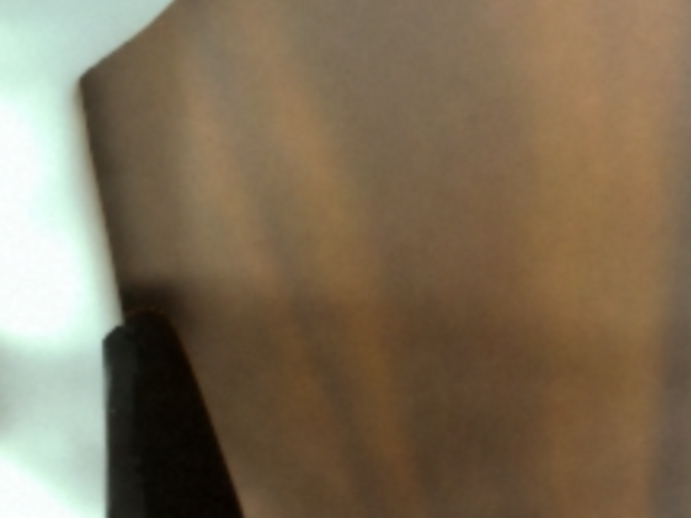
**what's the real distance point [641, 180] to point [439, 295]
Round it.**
Around 0.02 m, point to point.

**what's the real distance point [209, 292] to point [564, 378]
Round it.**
Around 0.03 m, point to point.

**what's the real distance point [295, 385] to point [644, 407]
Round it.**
Around 0.03 m, point to point.

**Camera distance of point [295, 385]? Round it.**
Estimated at 0.12 m.

